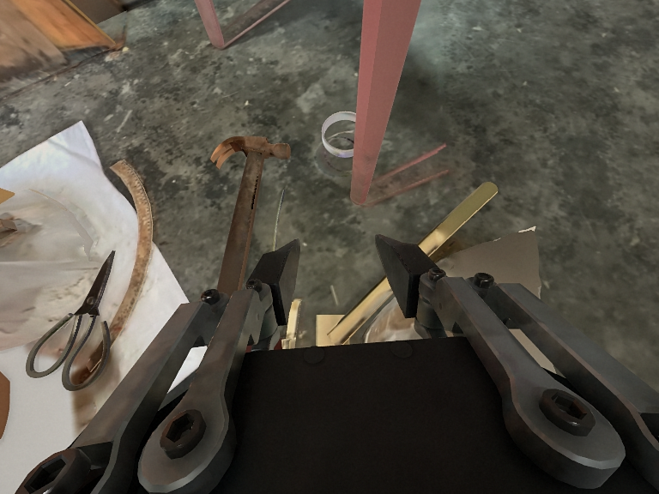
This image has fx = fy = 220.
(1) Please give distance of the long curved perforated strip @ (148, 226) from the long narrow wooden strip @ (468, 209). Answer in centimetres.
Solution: About 51.0 centimetres apart.
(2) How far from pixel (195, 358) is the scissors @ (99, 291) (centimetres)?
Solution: Somewhere around 18.3 centimetres.
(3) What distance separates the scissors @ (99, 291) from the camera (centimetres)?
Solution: About 33.3 centimetres from the camera.
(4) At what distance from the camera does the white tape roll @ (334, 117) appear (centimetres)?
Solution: Maybe 39.7 centimetres.
